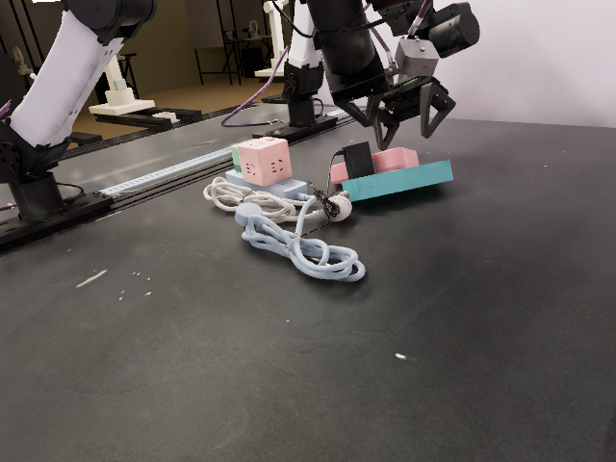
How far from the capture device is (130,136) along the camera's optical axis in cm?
131.7

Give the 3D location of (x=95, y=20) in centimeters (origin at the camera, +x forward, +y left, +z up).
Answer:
(50.0, 23.7, 23.4)

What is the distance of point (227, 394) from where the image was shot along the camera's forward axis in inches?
13.53

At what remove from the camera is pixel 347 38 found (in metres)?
0.488

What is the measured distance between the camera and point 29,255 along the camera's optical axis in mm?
618

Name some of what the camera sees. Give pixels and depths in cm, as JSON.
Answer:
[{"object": "teal power strip", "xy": [360, 190], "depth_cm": 62.5}, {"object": "black plug", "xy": [354, 164], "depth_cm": 64.5}]

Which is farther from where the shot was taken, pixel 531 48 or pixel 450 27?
pixel 531 48

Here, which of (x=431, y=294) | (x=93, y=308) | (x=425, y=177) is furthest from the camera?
(x=425, y=177)

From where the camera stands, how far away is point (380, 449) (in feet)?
0.940

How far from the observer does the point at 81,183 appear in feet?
2.969

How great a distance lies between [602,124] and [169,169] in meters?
0.916

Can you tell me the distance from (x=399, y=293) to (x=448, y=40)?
477 millimetres

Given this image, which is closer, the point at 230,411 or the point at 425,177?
the point at 230,411

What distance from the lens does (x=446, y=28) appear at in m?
0.717

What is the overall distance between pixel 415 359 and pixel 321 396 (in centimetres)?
8.3

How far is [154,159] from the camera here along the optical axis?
40.20 inches

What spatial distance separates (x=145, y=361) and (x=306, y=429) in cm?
16.6

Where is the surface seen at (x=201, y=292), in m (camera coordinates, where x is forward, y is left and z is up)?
(0.484, 0.116, -0.067)
